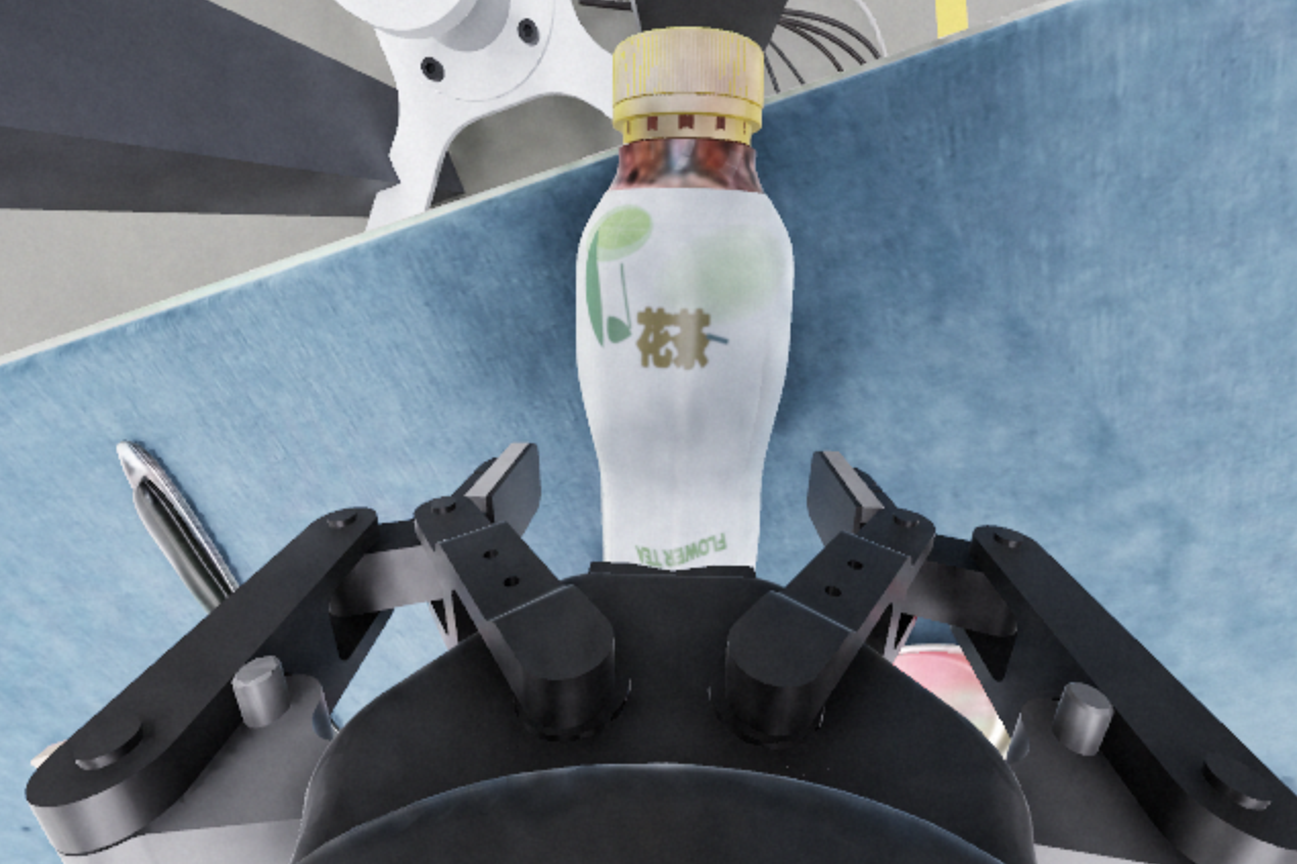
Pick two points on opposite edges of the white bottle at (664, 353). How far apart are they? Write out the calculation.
Physical size ≈ 5.8 cm
Opposite edges: (576, 353), (788, 353)
Size in pixels = 788 - 576 = 212 px
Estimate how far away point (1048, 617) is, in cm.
7.6
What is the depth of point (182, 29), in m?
0.389
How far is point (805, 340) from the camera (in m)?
0.177
